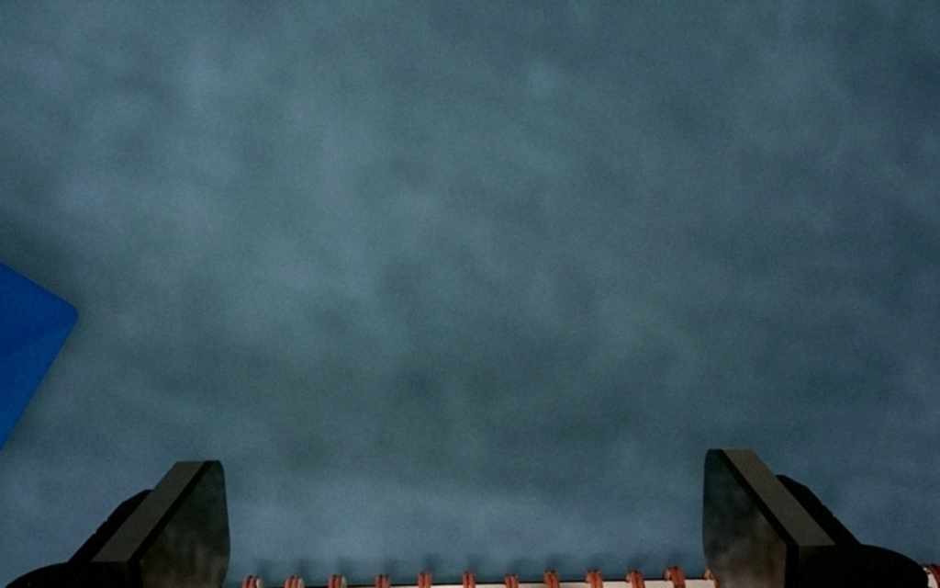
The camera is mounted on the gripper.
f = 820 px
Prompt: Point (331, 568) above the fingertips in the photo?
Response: no

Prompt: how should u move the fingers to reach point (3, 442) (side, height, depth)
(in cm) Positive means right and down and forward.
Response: (-8.9, -0.7, +0.7)

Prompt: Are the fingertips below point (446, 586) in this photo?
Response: no

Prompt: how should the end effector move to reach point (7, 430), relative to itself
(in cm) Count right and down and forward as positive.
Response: (-8.7, -1.0, +0.6)

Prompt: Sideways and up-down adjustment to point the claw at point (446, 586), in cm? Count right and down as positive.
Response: (-0.4, +2.6)

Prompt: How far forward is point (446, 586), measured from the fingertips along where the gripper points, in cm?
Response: 1.0

